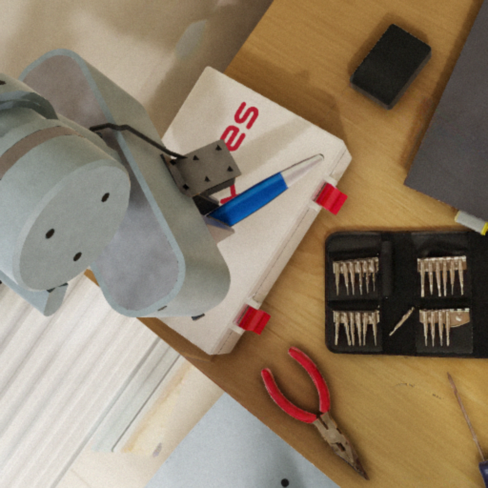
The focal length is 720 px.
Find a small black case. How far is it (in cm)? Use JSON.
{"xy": [376, 71], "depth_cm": 61.9}
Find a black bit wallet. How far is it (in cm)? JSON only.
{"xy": [446, 267], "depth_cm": 60.1}
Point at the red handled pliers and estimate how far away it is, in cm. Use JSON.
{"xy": [335, 436], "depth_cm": 60.7}
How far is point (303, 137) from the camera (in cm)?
59.2
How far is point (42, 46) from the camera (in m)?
0.566
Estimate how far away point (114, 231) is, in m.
0.253
